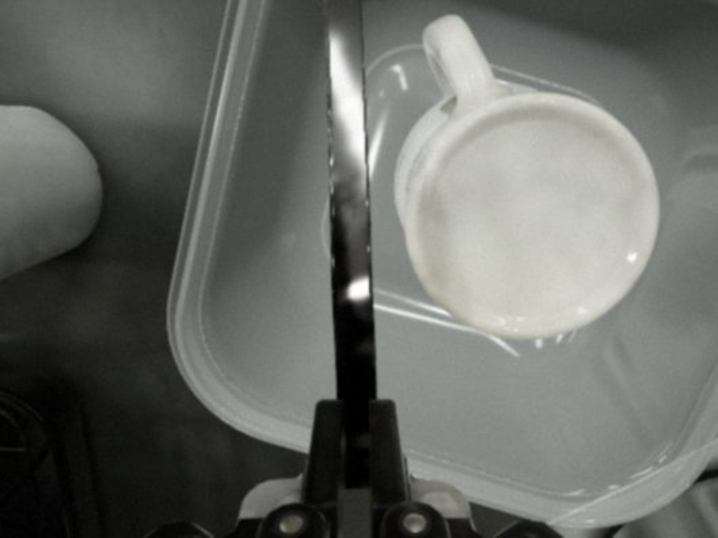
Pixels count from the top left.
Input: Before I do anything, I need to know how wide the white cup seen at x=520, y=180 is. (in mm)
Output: The width across the white cup seen at x=520, y=180 works out to 69 millimeters.
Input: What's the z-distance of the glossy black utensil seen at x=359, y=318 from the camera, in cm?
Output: The z-distance from the camera to the glossy black utensil seen at x=359, y=318 is 14.6 centimeters.
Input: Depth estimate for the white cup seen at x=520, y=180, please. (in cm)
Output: Along the camera's viewing axis, the white cup seen at x=520, y=180 is 17.5 centimeters out.
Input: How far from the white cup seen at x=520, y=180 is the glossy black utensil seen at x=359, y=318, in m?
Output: The distance separating the glossy black utensil seen at x=359, y=318 and the white cup seen at x=520, y=180 is roughly 0.066 meters.
